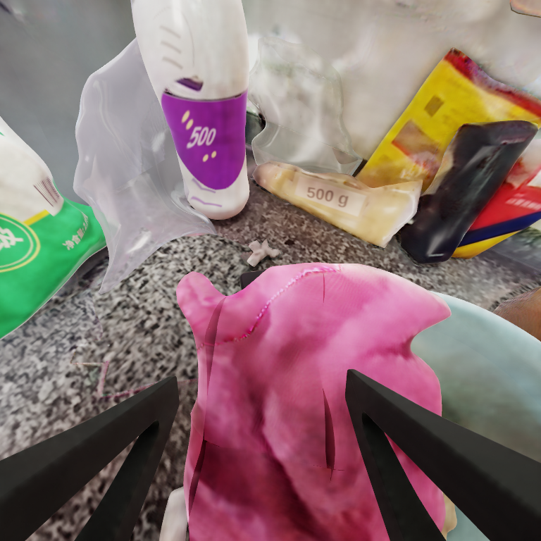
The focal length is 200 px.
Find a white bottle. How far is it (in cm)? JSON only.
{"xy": [199, 92], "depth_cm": 17.5}
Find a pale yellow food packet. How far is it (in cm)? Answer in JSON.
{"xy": [380, 204], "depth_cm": 31.2}
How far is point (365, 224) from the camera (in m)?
0.33
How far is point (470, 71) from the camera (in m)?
0.23
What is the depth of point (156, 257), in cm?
27.9
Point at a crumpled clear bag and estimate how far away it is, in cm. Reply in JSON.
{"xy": [278, 91], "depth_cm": 30.9}
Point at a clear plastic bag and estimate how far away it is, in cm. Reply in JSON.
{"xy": [153, 211], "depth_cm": 22.2}
